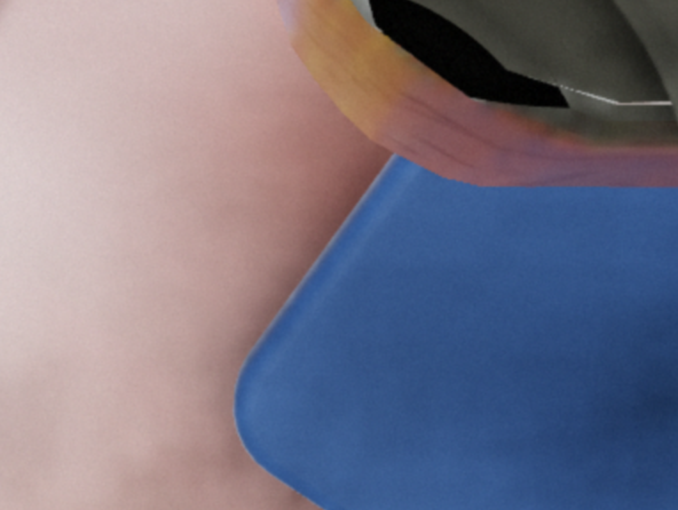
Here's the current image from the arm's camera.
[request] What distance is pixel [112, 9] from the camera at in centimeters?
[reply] 14.9 cm
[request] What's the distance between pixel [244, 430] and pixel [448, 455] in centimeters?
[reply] 2.7 cm
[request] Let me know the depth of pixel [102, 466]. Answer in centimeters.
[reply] 15.9 cm
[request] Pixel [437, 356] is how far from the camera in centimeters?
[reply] 14.9 cm
